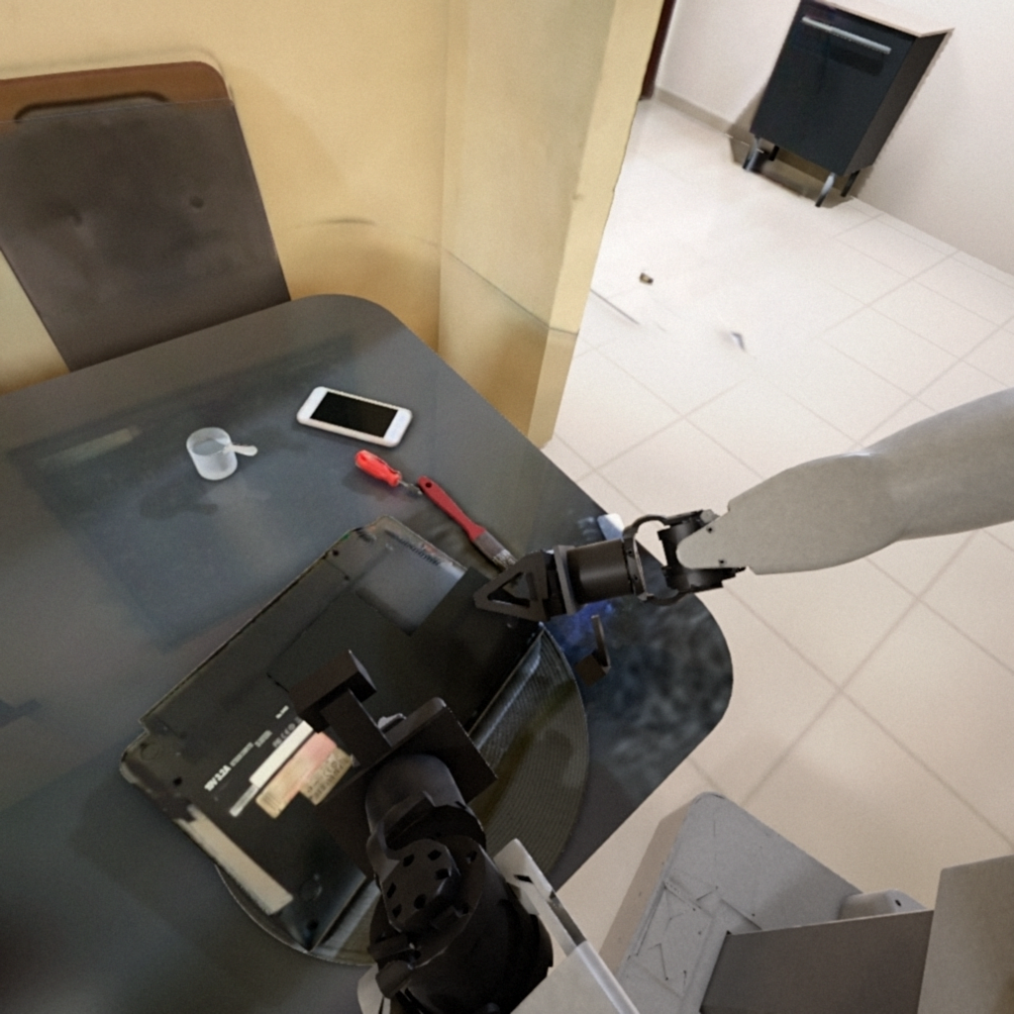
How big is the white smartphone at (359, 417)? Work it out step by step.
Real size: about 14.6 cm
Edge pixels: (305, 403), (404, 430)
Apparent size = sqrt((404 - 305)^2 + (430 - 403)^2) = 103 px
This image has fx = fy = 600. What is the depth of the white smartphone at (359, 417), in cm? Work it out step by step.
Depth = focal length * real size / apparent size = 600 * 14.6 / 103 = 85.0 cm
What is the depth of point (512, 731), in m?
0.597
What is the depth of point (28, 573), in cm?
64.2
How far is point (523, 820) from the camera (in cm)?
54.9
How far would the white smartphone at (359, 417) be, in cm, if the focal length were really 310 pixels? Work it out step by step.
Depth = focal length * real size / apparent size = 310 * 14.6 / 103 = 43.9 cm
